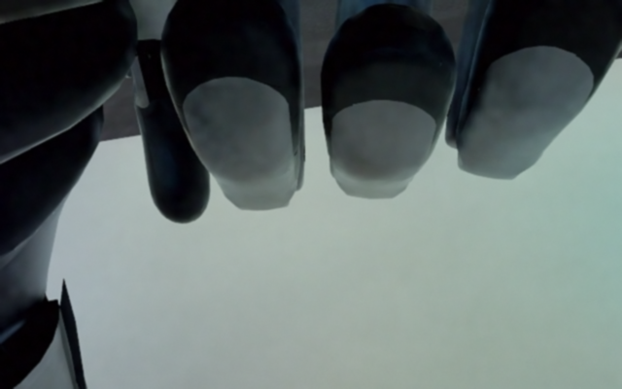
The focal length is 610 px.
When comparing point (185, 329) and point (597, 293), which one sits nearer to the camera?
point (597, 293)

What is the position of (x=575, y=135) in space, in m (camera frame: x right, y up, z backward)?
(0.248, 0.055, -0.568)

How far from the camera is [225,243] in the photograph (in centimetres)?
51.7

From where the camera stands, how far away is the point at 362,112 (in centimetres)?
5.9

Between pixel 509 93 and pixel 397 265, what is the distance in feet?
1.287

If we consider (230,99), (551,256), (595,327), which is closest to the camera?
(230,99)

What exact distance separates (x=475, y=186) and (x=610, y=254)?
0.134m

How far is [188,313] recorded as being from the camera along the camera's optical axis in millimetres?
443

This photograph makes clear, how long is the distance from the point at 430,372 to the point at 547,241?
0.493 ft

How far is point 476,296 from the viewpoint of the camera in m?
0.403

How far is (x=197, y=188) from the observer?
12.3 centimetres

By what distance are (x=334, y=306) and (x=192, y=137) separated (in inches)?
14.44

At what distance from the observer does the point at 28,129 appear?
3.1 centimetres

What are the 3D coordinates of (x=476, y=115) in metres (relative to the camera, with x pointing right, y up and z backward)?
(0.019, 0.009, -0.068)

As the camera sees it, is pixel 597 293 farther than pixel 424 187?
No

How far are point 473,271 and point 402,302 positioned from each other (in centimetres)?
5.7

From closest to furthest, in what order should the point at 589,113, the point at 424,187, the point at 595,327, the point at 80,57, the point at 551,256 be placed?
the point at 80,57 < the point at 595,327 < the point at 551,256 < the point at 424,187 < the point at 589,113

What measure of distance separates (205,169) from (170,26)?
74 millimetres

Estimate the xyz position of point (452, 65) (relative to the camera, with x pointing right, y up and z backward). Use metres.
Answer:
(0.013, 0.012, -0.054)

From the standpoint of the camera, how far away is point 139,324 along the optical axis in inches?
17.43

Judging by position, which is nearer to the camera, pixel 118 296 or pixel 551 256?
pixel 551 256

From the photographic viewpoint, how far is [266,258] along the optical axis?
1.596 ft

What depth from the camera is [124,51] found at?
3.8cm
